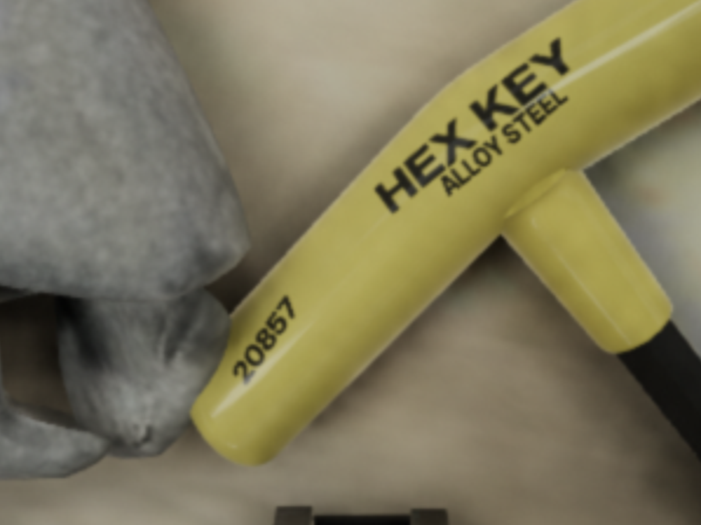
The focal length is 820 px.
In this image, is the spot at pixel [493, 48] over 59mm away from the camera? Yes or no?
Yes.
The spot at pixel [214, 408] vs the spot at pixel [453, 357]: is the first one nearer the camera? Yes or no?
Yes.
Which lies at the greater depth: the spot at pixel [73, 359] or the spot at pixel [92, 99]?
spot at pixel [73, 359]
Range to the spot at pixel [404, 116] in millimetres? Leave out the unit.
135
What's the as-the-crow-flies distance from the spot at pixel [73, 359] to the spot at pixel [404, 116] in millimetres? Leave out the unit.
68
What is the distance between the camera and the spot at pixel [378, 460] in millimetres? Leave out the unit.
151
